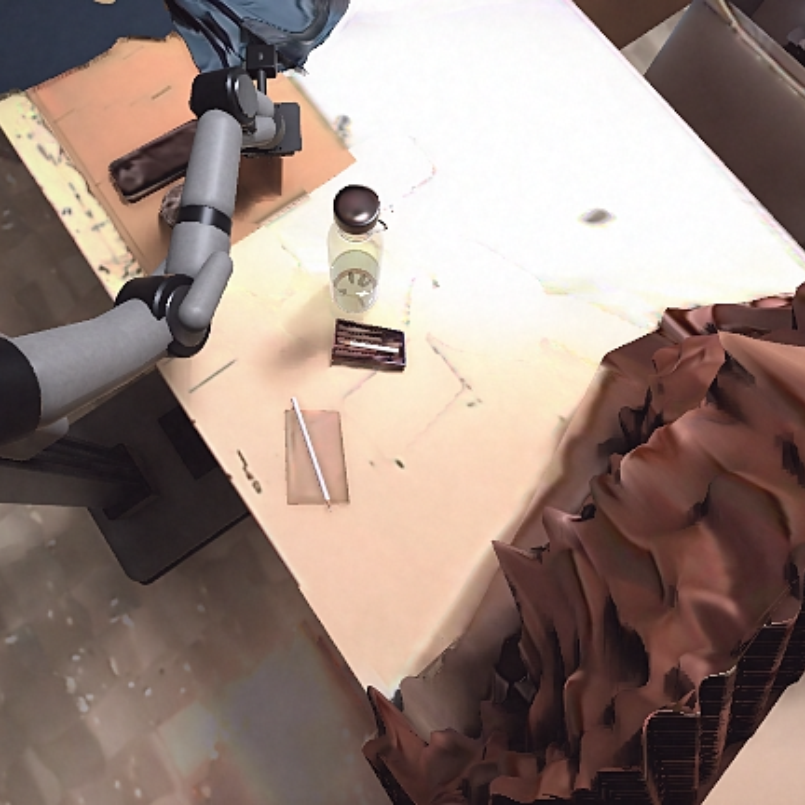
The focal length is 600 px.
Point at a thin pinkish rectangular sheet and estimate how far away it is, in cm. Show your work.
Pixel: (328, 457)
Edge pixels: (319, 410), (349, 502)
Size in the image = sqrt((349 - 319)^2 + (502 - 410)^2) = 97 px
Actual size: about 14.3 cm
Distance = focal length * actual size / size in the image = 600 * 14.3 / 97 = 88.5 cm
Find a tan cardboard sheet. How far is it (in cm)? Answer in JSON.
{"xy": [99, 101], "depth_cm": 101.6}
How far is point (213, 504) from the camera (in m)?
1.585
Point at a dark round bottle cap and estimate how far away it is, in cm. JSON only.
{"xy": [366, 204], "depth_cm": 67.7}
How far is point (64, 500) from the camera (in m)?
1.234
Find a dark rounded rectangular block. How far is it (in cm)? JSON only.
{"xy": [164, 151], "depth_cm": 97.6}
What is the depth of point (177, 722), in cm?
167.3
